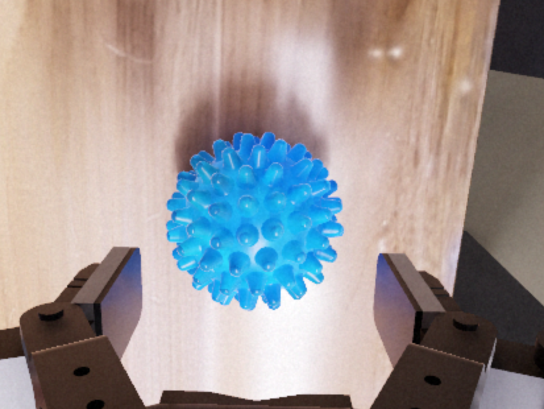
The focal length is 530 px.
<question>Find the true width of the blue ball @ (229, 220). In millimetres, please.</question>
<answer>64</answer>
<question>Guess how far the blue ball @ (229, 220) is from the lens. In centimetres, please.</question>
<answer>17.9</answer>
